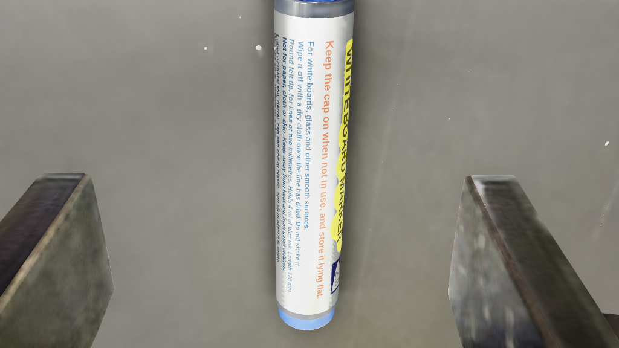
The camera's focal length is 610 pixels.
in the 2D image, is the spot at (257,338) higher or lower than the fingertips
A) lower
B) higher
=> A
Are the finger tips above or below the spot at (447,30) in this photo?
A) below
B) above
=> A
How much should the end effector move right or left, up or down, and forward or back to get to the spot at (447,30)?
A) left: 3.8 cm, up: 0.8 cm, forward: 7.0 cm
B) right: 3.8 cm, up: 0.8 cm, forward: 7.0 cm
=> B
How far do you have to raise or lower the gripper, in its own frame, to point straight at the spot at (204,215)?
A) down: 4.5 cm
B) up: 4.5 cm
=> A
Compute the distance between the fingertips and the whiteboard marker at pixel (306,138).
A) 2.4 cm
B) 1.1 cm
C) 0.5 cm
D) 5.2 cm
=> D
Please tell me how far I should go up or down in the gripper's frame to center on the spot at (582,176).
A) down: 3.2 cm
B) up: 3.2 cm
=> A
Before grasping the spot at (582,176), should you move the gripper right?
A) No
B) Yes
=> B
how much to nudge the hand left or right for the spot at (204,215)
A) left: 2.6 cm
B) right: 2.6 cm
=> A
